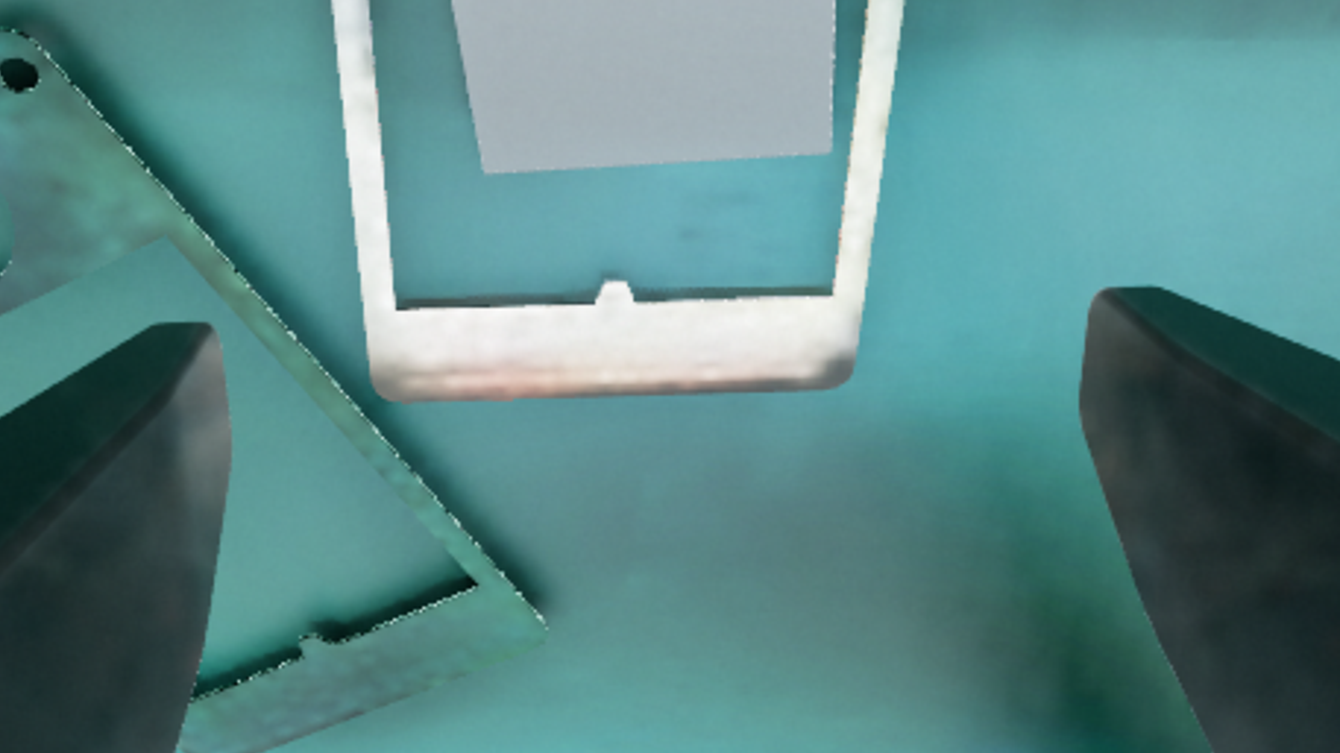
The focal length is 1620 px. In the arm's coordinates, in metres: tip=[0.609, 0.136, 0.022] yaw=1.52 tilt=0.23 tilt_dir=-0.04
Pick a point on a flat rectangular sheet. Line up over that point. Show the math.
Flat rectangular sheet: pixel (552, 95)
Where the gripper would land: (617, 55)
Error right in the picture ~ -0.006 m
Error up in the picture ~ -0.003 m
Picture right, in the arm's axes = (cos(yaw), sin(yaw)) = (cos(1.52), sin(1.52)) = (0.051, 0.999)
Picture up, in the arm's axes = (-sin(yaw), cos(yaw)) = (-0.999, 0.051)
Move = error right * picture right + error up * picture up = -0.006 * (0.051, 0.999) + (-0.003) * (-0.999, 0.051) = (0.003, -0.006) m
Target = tip + move = (0.609, 0.136) + (0.003, -0.006) = (0.612, 0.130) m
Distance to move = sqrt(0.003**2 + (-0.006)**2) = 0.007 m
Lined up to begin with (within 0.02 m)? 0.007 < 0.02, so yes
